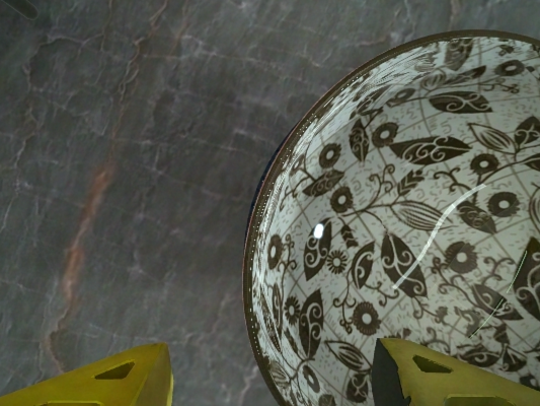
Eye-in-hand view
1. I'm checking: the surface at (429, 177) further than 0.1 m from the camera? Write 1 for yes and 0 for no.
1
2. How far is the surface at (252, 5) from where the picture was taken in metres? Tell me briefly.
Close to 0.192 m.
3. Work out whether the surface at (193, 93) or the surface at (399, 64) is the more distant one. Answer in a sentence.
The surface at (193, 93) is deeper.
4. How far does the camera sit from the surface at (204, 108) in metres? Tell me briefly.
Depth: 0.194 m.
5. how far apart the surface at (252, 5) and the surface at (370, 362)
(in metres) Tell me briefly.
Around 0.137 m, point to point.
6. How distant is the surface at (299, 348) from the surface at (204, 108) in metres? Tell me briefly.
Approximately 0.098 m.
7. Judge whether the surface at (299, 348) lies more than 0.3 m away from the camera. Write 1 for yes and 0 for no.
0
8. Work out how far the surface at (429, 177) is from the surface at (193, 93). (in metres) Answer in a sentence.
My estimate is 0.093 m.
